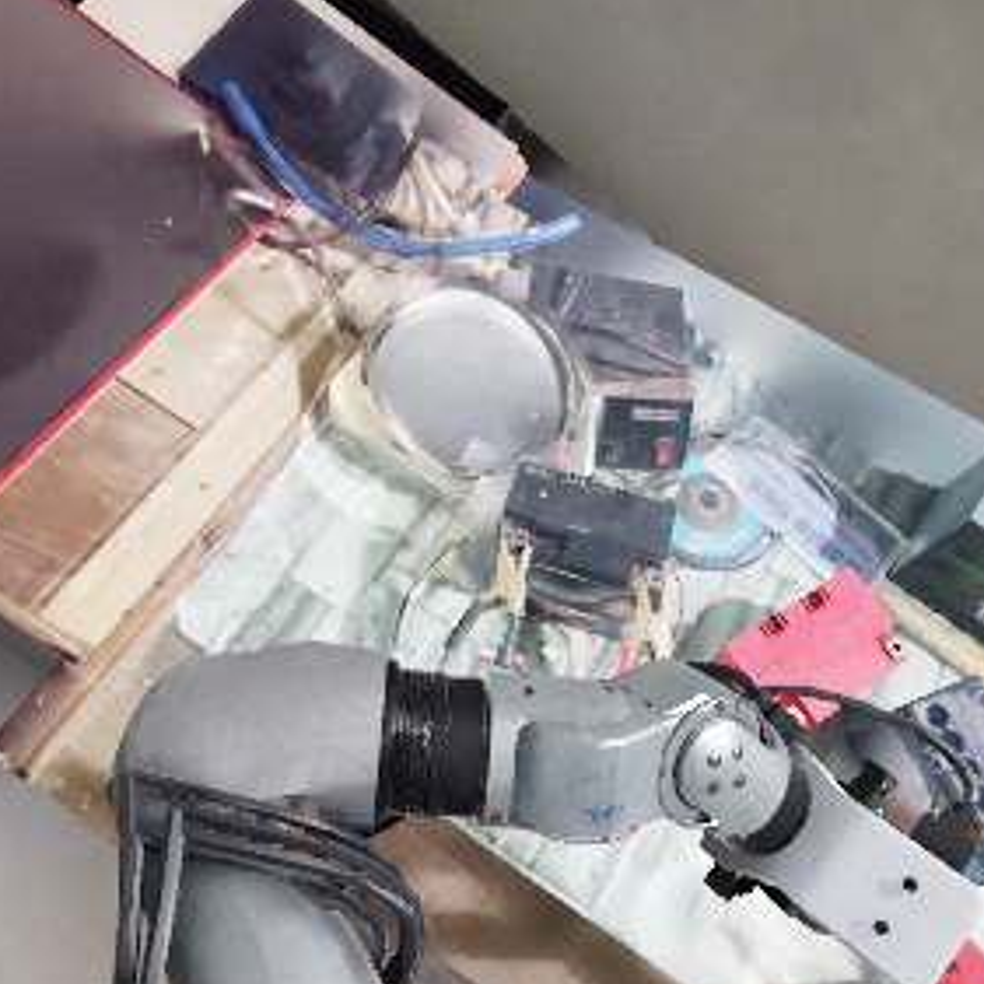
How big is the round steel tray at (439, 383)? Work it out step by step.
Physical size ≈ 16.2 cm
Edges: (360, 383), (574, 383)
Size in the image = 574 − 360 = 214 px
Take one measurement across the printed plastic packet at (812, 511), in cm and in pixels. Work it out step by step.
Physical size ≈ 16.0 cm
Edges: (724, 435), (885, 574)
Size in the image = √((885 − 724)² + (574 − 435)²) = 213 px
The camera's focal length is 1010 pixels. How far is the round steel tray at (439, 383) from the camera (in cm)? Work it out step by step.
Depth = focal length × physical size / size in the image = 1010 × 16.2 / 214 = 76.5 cm
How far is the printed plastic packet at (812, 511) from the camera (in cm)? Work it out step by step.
Depth = focal length × physical size / size in the image = 1010 × 16.0 / 213 = 75.9 cm
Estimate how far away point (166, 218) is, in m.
0.802
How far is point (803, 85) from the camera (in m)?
1.441
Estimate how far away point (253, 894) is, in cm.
34.0
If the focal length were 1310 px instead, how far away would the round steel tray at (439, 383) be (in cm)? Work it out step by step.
Depth = focal length × physical size / size in the image = 1310 × 16.2 / 214 = 99.2 cm
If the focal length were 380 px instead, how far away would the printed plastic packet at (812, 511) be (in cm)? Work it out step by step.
Depth = focal length × physical size / size in the image = 380 × 16.0 / 213 = 28.5 cm
